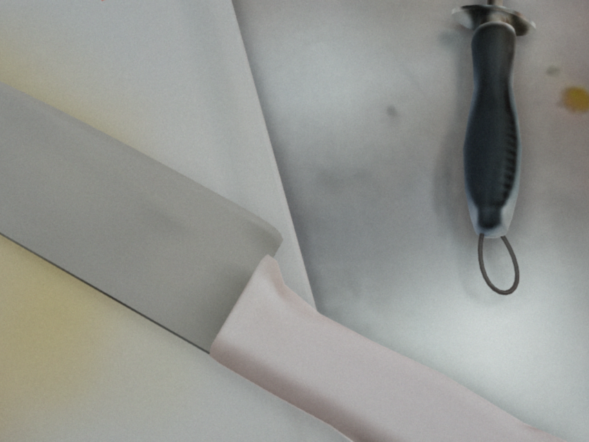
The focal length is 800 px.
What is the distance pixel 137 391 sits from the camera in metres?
0.254

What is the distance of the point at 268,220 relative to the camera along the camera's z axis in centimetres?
28.4

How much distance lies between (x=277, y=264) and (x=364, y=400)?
5.3 centimetres

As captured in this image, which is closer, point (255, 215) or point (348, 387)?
point (348, 387)

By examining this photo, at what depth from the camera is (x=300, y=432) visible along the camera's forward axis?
25.9 centimetres

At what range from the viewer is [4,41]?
29.2cm

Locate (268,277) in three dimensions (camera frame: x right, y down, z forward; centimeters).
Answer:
(-0.9, 1.9, 26.2)

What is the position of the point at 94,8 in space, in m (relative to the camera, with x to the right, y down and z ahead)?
(-0.077, -0.082, 0.304)

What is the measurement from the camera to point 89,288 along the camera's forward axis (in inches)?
10.39

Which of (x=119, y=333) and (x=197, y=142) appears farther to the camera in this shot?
(x=197, y=142)

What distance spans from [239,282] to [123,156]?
61 mm

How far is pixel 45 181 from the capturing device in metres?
0.270

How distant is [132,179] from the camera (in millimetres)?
276

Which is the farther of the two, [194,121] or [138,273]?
[194,121]

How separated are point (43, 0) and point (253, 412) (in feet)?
0.570

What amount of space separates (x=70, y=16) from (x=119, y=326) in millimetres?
123

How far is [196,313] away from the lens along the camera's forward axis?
0.261m

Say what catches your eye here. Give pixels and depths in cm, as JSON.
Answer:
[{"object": "white handled kitchen knife", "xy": [119, 231], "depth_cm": 26.7}, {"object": "knife sharpening steel", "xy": [487, 131], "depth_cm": 30.4}]
